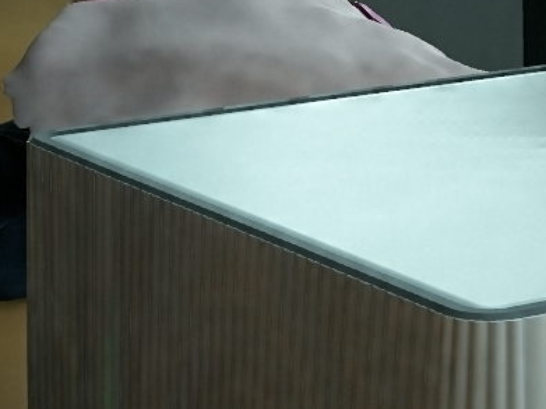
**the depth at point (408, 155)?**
Looks like 78.1 cm.

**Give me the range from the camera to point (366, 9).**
Roughly 141.0 cm from the viewpoint.

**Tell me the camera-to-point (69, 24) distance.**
132.0 cm from the camera.

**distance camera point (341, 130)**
Roughly 82.1 cm from the viewpoint.

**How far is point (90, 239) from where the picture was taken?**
Its depth is about 77.9 cm.

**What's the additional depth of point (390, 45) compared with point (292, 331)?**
About 64.3 cm.

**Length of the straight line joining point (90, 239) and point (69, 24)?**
Approximately 55.3 cm.

